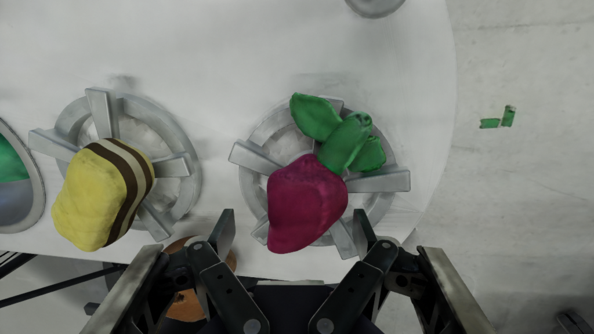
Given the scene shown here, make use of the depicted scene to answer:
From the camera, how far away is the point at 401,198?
0.217 m

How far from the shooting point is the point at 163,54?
192 millimetres

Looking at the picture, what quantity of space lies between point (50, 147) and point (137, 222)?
92 millimetres

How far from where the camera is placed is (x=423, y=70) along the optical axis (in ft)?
0.580

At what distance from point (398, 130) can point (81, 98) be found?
0.253 metres

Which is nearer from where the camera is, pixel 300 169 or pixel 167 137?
pixel 300 169

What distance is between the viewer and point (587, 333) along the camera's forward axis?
73.0 cm

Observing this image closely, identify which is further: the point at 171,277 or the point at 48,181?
the point at 48,181

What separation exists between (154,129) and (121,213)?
0.227 ft

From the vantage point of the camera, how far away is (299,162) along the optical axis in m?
0.172

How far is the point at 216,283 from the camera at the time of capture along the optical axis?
10.3 centimetres

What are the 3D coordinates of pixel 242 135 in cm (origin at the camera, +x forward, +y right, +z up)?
(21.1, -4.5, 2.6)

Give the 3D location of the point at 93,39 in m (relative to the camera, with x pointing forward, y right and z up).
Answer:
(0.193, -0.157, 0.098)

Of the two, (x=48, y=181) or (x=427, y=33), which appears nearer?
(x=427, y=33)

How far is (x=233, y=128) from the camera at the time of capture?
20.9cm

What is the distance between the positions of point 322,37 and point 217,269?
160mm

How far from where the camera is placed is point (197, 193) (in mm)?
234
